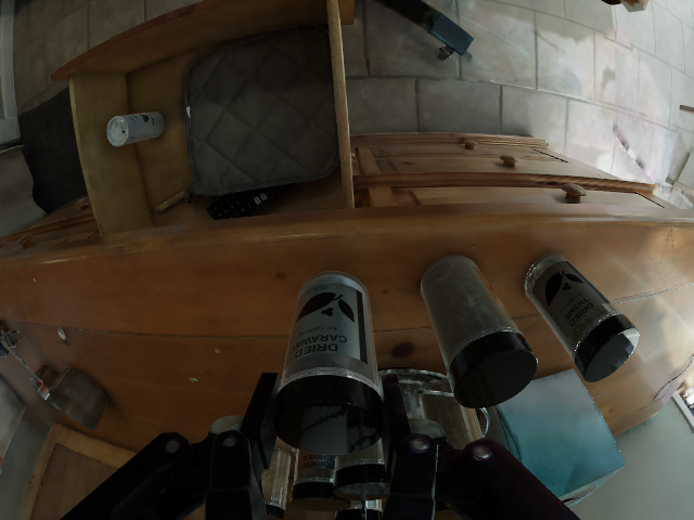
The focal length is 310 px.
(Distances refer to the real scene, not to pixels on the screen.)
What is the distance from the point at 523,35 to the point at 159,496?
130.3 centimetres

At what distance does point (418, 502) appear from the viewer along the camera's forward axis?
5.5 cm

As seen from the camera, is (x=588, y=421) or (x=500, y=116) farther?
(x=500, y=116)

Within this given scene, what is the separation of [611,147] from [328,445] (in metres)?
1.52

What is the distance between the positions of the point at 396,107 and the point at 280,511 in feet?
3.43

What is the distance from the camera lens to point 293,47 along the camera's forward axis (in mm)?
324

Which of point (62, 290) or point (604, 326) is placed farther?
point (62, 290)

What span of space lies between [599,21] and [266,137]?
1.41m

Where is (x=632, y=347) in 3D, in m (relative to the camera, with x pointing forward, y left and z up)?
(0.123, -0.170, -0.052)

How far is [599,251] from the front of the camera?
0.19m

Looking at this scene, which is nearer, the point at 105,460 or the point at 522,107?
the point at 105,460

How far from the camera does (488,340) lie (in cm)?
12.4

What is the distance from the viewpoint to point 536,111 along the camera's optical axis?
894mm

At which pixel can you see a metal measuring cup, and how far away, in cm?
(90, 395), 26.3 cm

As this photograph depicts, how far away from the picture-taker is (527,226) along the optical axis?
0.607 feet

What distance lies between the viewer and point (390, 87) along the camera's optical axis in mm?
885

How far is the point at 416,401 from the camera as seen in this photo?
0.26 metres

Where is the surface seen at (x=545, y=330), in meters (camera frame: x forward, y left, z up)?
(0.232, -0.178, -0.064)
